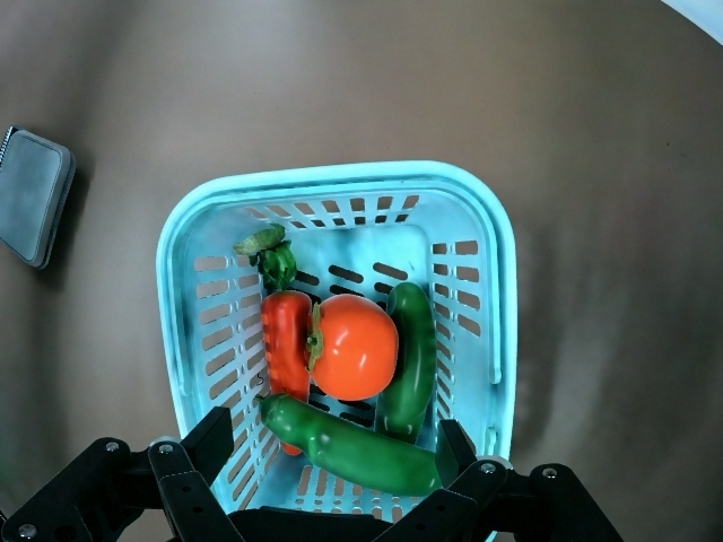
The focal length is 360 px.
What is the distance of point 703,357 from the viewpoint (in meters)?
0.332

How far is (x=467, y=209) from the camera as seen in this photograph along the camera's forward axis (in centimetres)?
19.2

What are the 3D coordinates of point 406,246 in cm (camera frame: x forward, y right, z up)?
(32.9, 4.1, 2.2)

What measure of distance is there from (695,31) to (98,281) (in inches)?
36.23

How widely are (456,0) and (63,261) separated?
553mm

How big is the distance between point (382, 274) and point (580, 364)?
23.8 centimetres

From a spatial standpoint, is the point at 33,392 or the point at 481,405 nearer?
the point at 481,405

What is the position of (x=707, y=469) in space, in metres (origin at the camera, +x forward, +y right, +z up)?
(0.340, 0.579, -0.331)

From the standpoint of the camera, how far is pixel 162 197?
33.3 centimetres

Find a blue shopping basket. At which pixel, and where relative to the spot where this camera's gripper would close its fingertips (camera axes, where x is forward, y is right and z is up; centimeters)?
(207, 220), offset (4.6, -7.8, 9.8)

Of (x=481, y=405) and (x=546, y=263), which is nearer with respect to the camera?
(x=481, y=405)

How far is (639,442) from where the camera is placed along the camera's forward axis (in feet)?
1.111

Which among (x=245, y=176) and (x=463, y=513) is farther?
(x=245, y=176)

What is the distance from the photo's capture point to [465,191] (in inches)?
7.12

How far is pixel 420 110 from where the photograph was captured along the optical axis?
0.325 meters

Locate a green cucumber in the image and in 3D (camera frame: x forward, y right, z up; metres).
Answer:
(306, 433), at (0.270, -0.044, -0.131)

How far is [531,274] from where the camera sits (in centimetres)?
33.1

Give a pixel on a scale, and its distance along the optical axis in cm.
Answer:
(32, 217), 29.7 cm

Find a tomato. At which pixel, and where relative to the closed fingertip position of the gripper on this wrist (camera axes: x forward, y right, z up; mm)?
[362,364], offset (93, 12, 5)

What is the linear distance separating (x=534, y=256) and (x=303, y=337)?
23.2 centimetres

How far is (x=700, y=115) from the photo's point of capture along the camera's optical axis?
12.42 inches
